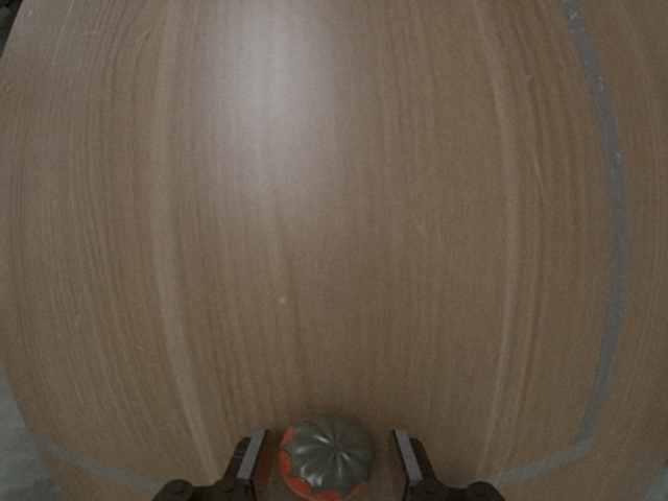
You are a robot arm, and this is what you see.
1. Vertically, in the gripper's view, how far is the point at <573, 137> from the jaws' center line?
6.2in up
2. How much do I need to move up or down, in my own frame, to center the gripper on the point at <184, 89>?
6.9in up
3. In the approach direction, what's the distance between the fingertips and the point at <573, 137>?
0.6in
4. The point at <605, 102>: does the gripper go up or down in its camera picture to point straight at it?
up
5. Do you need to move left to be aligned with the point at <184, 89>? (Y/N)
Y
6. What is the lateral distance, with direction, from the gripper tips to the point at <605, 102>?
6.9in to the right
7. To center the gripper on the point at <573, 137>, go left or right?
right
